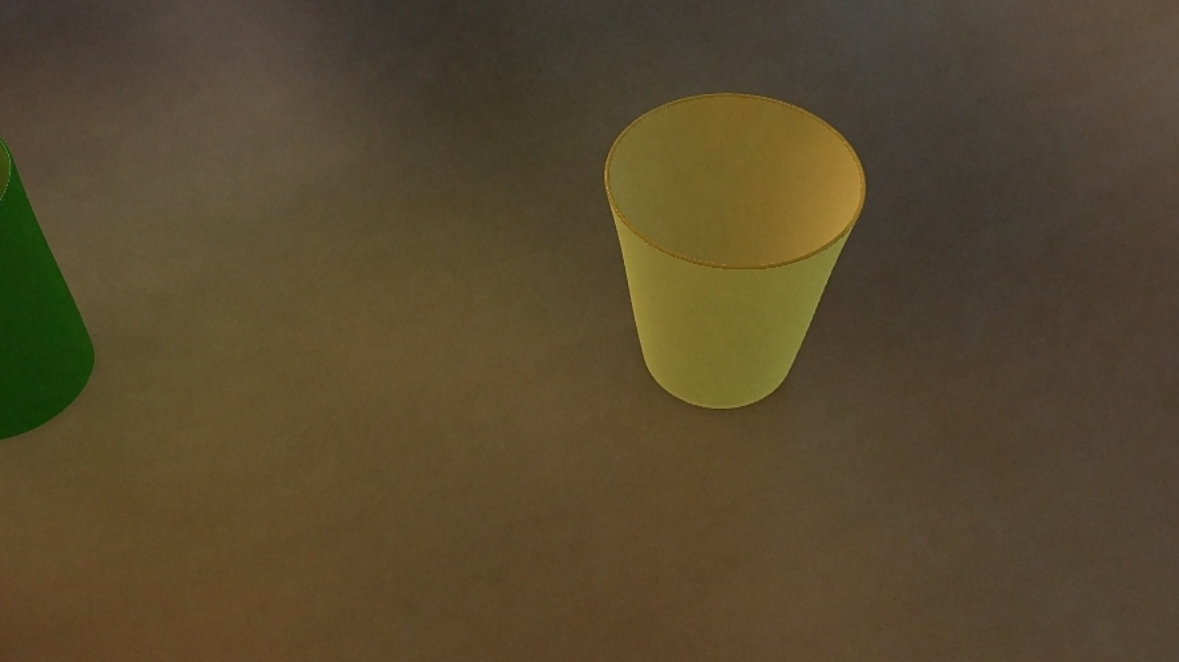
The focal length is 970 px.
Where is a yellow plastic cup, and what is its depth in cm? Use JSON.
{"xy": [712, 296], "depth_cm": 27.6}
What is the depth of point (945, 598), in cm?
29.3
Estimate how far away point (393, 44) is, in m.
0.47
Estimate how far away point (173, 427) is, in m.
0.33
